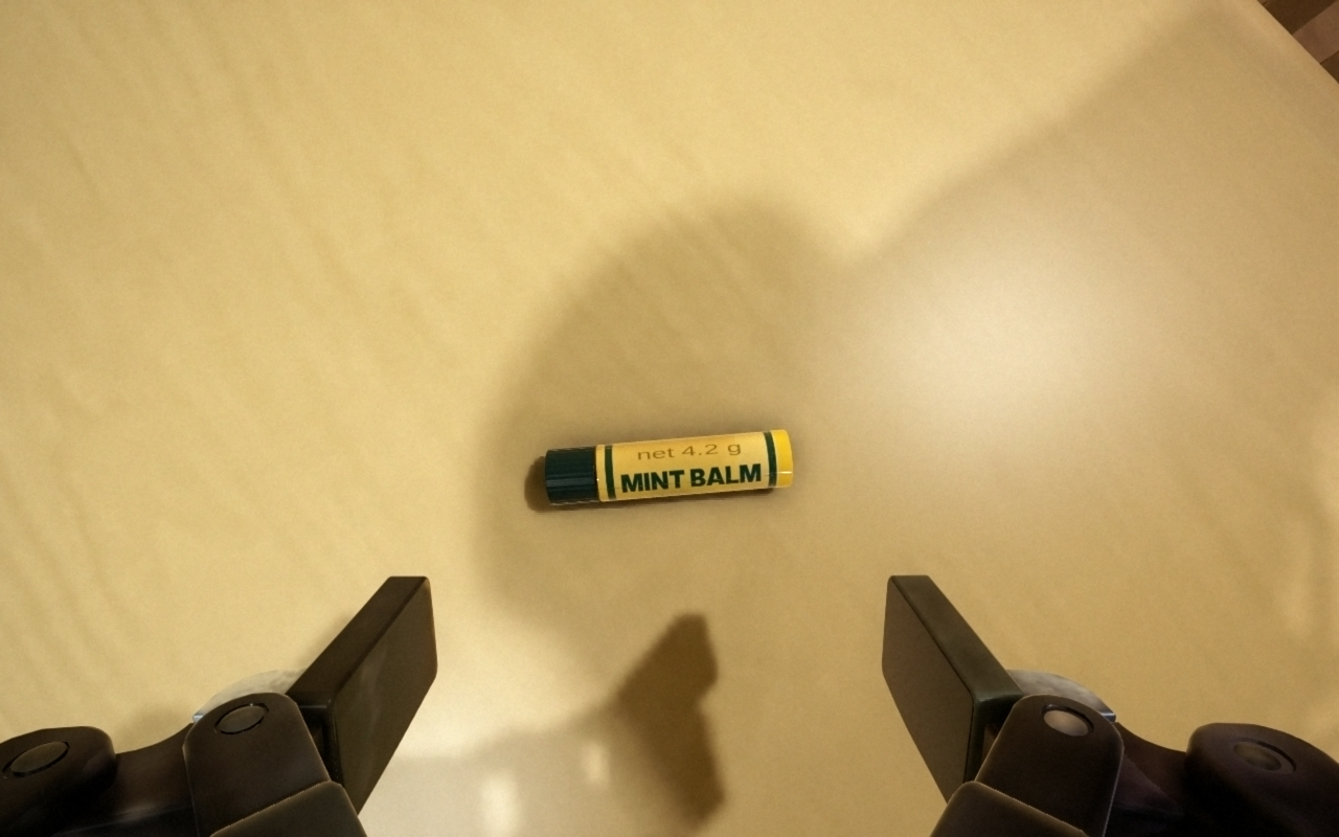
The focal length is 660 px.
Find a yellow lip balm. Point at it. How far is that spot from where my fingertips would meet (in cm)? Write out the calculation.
Where the fingertips would meet: at (661, 590), depth ~ 13.9 cm
Yellow lip balm: at (630, 466), depth ~ 17.9 cm
Ahead = object depth - fingertip depth = 17.9 - 13.9 = 4.0 cm
Right of the fingertips ~ -0.9 cm
Down from the fingertips ~ -2.3 cm
Distance = sqrt(ahead**2 + right**2 + down**2) = sqrt(4.0**2 + (-0.9)**2 + (-2.3)**2) = 4.7 cm
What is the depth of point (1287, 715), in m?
0.188
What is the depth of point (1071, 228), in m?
0.205
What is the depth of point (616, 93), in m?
0.209
